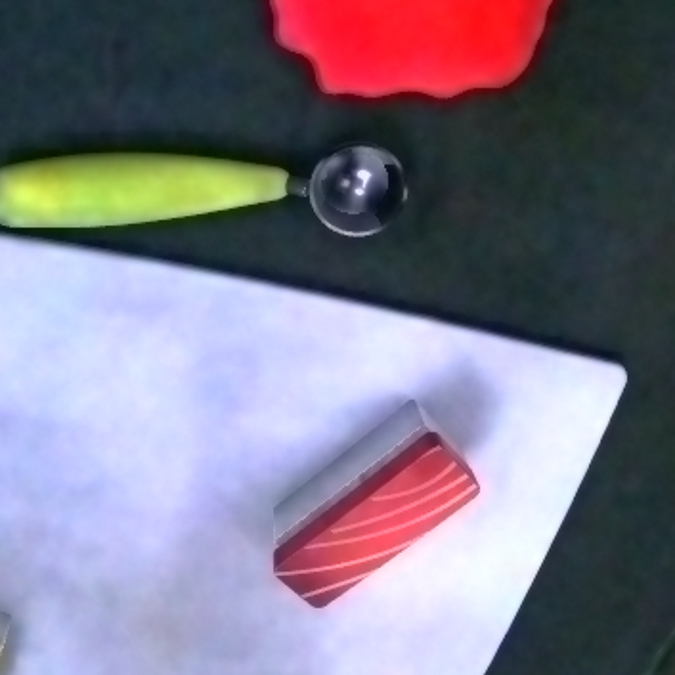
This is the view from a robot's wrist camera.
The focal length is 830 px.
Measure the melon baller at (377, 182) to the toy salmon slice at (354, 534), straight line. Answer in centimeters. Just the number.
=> 11.8
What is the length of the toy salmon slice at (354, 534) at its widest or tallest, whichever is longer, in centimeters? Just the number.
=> 7.6
